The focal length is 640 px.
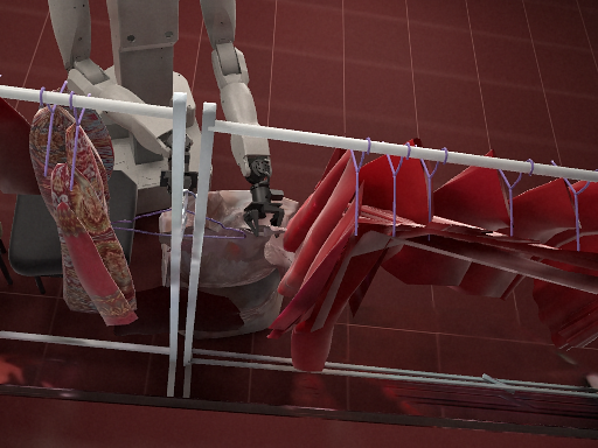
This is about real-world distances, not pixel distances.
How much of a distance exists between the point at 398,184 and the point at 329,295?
1.069 feet

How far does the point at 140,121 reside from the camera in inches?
73.29

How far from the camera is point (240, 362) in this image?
2474mm

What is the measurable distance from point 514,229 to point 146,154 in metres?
1.557

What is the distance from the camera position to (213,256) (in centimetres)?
204.2

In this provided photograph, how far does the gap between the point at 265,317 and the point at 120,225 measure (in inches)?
27.98

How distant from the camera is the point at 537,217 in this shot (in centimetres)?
161.2

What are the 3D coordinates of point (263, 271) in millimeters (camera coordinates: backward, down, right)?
(-2174, 161, -121)

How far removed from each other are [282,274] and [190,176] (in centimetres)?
55.9

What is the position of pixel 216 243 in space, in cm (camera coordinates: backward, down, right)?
(-198.9, 6.0, -25.6)

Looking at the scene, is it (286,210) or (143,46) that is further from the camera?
(286,210)

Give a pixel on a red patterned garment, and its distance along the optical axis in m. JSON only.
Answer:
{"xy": [85, 211], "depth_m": 1.404}

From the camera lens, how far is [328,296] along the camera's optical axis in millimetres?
1606

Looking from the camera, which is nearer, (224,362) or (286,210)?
(286,210)

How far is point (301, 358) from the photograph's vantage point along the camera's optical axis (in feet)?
6.843

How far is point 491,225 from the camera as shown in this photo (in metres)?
1.617

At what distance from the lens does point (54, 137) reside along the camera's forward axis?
1399mm

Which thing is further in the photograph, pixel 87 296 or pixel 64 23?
pixel 64 23
